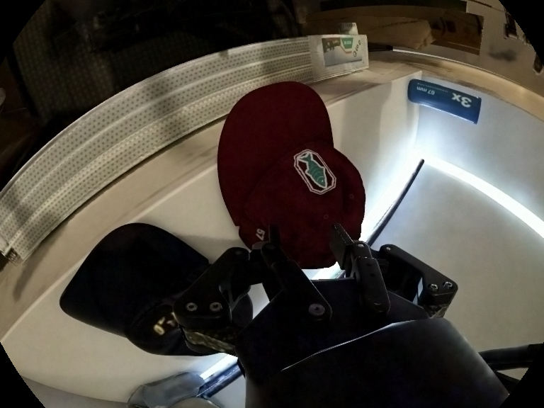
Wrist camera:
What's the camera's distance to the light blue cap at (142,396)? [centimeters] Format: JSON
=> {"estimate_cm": 24.5}
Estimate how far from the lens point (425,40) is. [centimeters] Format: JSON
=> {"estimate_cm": 52.4}
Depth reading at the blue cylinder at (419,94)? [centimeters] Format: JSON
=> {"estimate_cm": 41.3}
